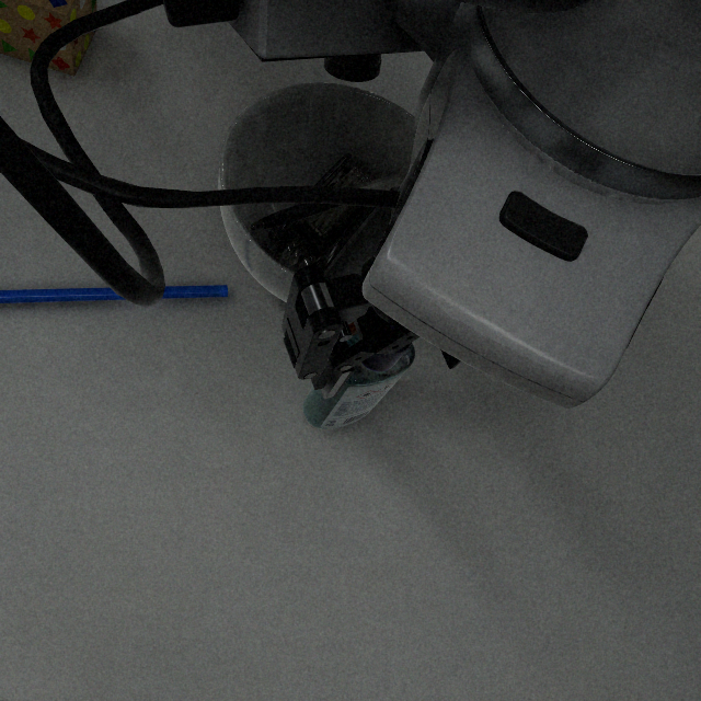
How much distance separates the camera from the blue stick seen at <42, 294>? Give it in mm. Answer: 415 millimeters.
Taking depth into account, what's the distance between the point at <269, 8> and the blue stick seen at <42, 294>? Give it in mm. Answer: 269 millimeters.
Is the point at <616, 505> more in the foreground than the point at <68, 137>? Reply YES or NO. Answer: NO.
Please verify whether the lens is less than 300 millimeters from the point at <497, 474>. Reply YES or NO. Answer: NO.
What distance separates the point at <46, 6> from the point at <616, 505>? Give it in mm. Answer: 498 millimeters.
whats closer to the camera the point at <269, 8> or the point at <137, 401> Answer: The point at <269, 8>.
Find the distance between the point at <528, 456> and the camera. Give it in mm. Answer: 466 millimeters.
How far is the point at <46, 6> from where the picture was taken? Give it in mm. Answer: 444 millimeters.
